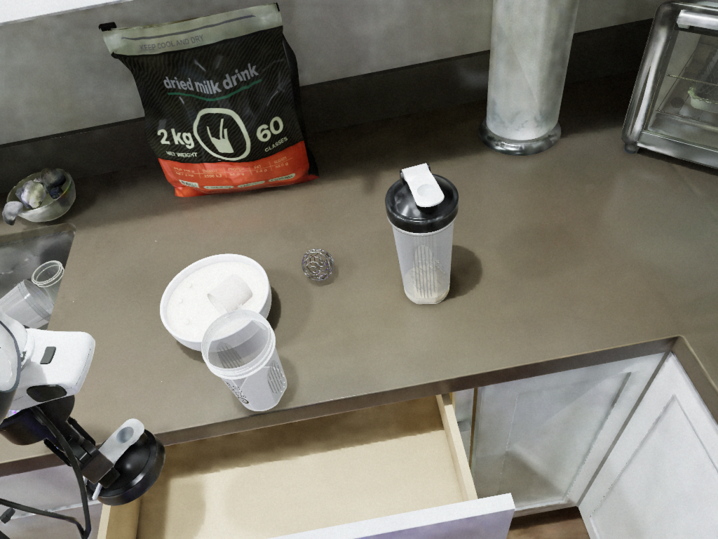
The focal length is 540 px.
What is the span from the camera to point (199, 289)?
2.738 ft

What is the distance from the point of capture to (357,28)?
3.328 ft

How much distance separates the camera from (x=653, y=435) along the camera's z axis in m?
0.899

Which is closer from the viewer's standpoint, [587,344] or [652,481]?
[587,344]

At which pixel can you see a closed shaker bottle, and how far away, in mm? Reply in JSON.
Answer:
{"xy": [423, 262], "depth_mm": 747}

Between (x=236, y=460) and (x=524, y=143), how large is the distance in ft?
2.511

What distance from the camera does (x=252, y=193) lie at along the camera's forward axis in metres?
1.054

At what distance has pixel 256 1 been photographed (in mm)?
954

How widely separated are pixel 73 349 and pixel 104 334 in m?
0.373

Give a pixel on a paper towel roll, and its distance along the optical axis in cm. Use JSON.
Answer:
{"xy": [519, 92], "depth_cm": 94.0}

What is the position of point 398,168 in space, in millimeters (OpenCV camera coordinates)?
(77, -196, 1046)

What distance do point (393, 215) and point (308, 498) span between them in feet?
1.518

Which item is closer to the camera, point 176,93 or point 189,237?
point 176,93

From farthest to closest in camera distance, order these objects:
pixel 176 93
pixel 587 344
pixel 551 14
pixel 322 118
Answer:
pixel 322 118, pixel 176 93, pixel 551 14, pixel 587 344

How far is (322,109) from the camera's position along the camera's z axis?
1116 millimetres

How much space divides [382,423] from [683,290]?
0.500 meters

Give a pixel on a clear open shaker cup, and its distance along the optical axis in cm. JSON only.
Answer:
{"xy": [250, 364], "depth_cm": 64.9}

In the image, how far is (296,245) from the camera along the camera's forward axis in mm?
947

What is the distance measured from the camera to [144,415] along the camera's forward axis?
0.770 m

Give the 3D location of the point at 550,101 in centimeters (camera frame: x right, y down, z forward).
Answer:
(34.1, -29.8, 96.1)
